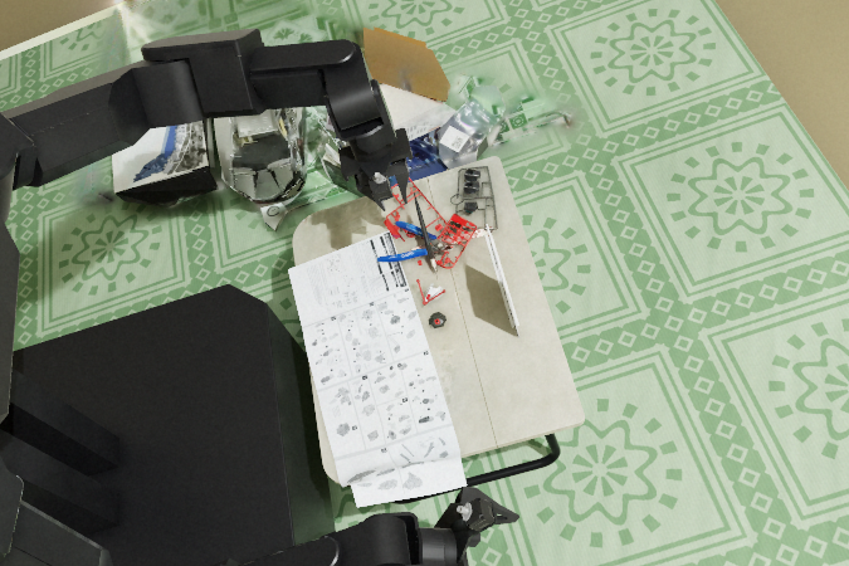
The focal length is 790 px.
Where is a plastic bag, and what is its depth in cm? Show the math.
Location: (460, 150)
Endpoints: (443, 162), (500, 93)
Size in pixels = √((500 - 443)² + (162 - 93)²) = 89 px
Real size ≈ 18.4 cm
Depth = focal length × real size / size in pixels = 790 × 18.4 / 89 = 163.3 cm
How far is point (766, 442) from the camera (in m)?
1.239
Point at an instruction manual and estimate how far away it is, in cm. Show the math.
Location: (347, 325)
Endpoints: (315, 386), (432, 357)
Size in pixels = √((432 - 315)² + (386 - 357)²) = 121 px
Real size ≈ 18.5 cm
Depth = focal length × real size / size in pixels = 790 × 18.5 / 121 = 120.8 cm
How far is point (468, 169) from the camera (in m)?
1.328
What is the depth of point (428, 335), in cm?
120.3
